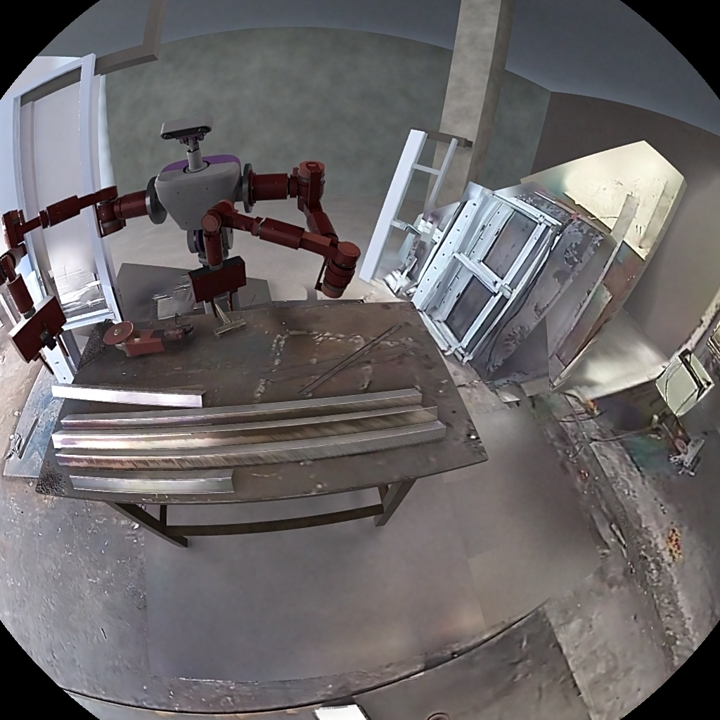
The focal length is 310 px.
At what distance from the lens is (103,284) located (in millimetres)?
1072

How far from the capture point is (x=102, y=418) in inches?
22.81

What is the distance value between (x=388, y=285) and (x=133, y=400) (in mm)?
2260

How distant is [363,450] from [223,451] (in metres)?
0.305

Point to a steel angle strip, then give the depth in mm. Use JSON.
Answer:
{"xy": [420, 430], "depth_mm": 682}

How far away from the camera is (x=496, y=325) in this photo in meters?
1.834

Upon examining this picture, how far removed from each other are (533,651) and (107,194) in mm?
2498

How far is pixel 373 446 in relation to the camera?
65.7 cm

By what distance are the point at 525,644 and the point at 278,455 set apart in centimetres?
142.3

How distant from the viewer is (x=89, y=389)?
625 millimetres

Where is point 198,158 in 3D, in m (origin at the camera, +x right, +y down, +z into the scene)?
(-0.492, -0.614, 0.701)

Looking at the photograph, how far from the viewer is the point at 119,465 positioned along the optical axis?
20.53 inches

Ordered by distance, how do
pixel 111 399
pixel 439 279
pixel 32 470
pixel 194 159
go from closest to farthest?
pixel 111 399, pixel 194 159, pixel 32 470, pixel 439 279

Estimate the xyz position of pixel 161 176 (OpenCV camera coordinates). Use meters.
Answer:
(-0.623, -0.577, 0.696)

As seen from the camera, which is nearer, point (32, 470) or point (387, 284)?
point (32, 470)

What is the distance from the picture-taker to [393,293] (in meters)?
2.544

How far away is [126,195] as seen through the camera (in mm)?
726

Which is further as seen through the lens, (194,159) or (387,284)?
(387,284)
